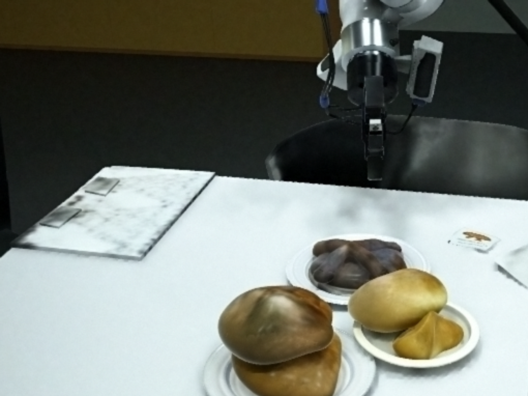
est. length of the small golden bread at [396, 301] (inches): 4
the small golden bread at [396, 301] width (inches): 3
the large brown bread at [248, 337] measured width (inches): 5
